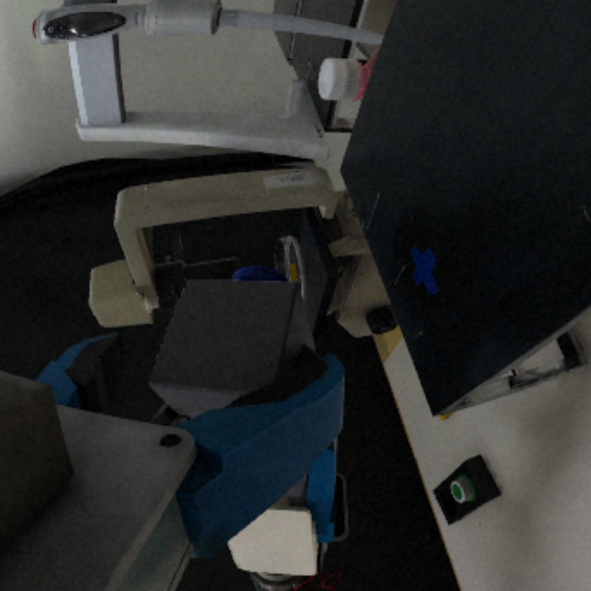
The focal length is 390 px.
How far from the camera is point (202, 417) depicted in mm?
116

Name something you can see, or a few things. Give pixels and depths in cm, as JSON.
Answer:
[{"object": "black rectangular holder", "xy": [462, 510], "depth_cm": 45.0}]

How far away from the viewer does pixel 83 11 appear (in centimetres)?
23.0

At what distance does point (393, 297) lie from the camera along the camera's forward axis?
29.3cm

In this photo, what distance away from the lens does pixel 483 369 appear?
193 mm

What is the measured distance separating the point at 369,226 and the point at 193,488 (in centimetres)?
26.9

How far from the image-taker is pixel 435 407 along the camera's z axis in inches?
9.84

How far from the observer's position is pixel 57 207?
0.954 metres

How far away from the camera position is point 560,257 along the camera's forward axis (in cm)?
13.3

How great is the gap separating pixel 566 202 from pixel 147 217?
0.340 m

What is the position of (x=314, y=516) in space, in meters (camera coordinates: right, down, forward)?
(0.008, 0.156, 0.249)

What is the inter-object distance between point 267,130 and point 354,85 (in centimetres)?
11.3

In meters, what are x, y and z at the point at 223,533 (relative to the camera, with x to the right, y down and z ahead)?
(-0.024, 0.069, 0.100)

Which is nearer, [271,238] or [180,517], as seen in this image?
[180,517]

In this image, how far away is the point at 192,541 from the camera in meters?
0.093

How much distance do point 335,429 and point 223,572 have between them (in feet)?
2.199

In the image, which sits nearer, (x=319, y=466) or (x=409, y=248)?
(x=319, y=466)

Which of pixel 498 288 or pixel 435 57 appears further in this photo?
pixel 435 57
